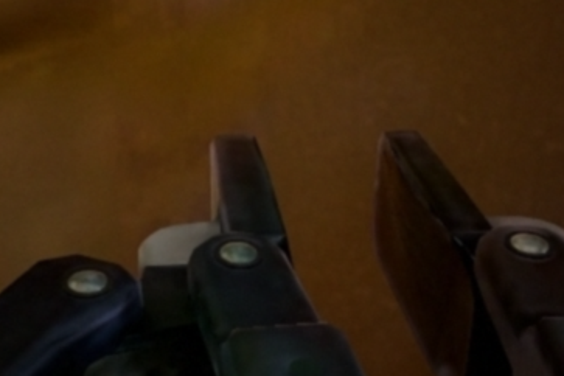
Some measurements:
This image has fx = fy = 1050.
(1) how far left or right do the fingers have to go to be in line with the point at [104, 87]
(A) right: 3.4 centimeters
(B) left: 3.4 centimeters
Solution: B
(2) Depth of the point at [104, 87] from the viewer?
(A) 11.5 centimeters
(B) 7.3 centimeters
(C) 18.2 centimeters
(D) 28.9 centimeters
Solution: D
